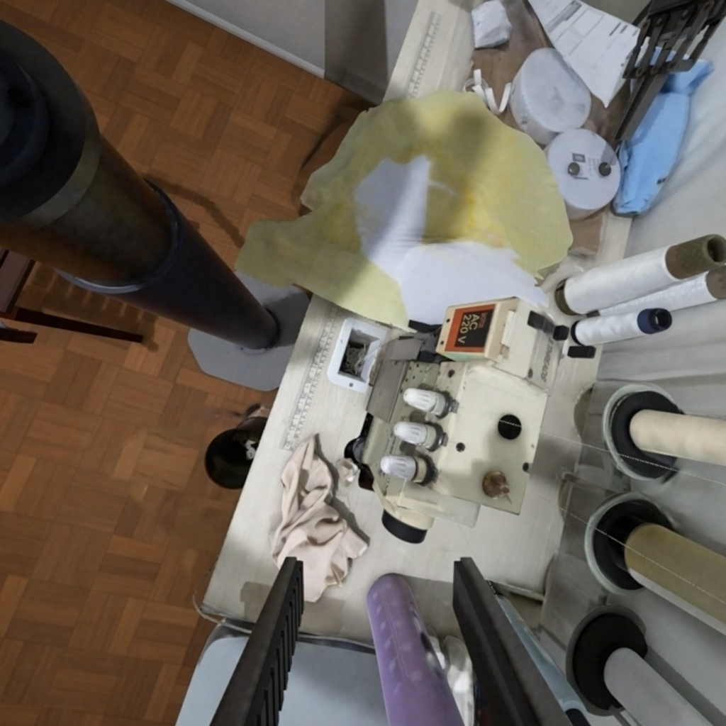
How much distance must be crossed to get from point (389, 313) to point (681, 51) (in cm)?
49.7

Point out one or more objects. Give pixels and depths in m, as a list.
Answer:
- large white thread cone (573,290): 0.426 m
- white elastic roll (587,152): 0.444 m

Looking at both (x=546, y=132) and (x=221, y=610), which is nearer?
(x=221, y=610)

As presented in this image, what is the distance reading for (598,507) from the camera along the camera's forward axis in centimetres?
31.4

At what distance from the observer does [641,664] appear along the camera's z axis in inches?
10.90

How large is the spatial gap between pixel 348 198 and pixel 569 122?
1.443 feet

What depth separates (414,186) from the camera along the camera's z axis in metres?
0.389

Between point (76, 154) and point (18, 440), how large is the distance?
4.614 feet

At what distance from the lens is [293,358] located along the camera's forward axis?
1.252 feet

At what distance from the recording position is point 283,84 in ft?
3.908

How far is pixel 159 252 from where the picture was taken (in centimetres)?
33.5

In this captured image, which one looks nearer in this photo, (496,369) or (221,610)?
(496,369)

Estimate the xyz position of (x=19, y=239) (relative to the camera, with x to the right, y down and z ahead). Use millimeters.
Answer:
(-318, -114, 227)

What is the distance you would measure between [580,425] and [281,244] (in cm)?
60.7

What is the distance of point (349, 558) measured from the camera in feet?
1.243

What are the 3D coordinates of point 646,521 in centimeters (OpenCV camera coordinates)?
(37.0, 20.7, 32.0)

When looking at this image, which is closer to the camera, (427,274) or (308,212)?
(427,274)

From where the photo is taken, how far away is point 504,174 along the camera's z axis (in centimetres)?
39.8
